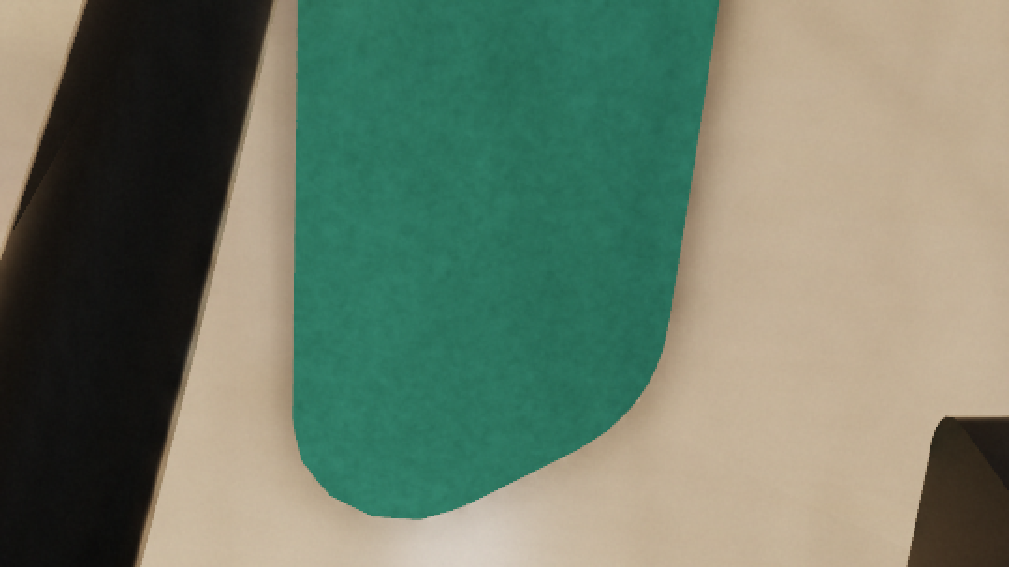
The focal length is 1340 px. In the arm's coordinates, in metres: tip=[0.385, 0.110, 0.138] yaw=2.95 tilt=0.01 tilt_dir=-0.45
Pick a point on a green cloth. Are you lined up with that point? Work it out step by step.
Green cloth: pixel (416, 216)
Where the gripper would land: (409, 107)
Offset right in the picture ~ 0.001 m
Offset up in the picture ~ -0.018 m
Picture right, in the arm's axes = (cos(yaw), sin(yaw)) = (cos(2.95), sin(2.95)) = (-0.982, 0.190)
Picture up, in the arm's axes = (-sin(yaw), cos(yaw)) = (-0.190, -0.982)
Move = offset right * picture right + offset up * picture up = 0.001 * (-0.982, 0.190) + (-0.018) * (-0.190, -0.982) = (0.002, 0.018) m
Goal = tip + move = (0.385, 0.110) + (0.002, 0.018) = (0.387, 0.128) m
Length of the move = sqrt(0.002**2 + 0.018**2) = 0.018 m
Lined up (within 0.02 m)? 0.018 < 0.02, so yes
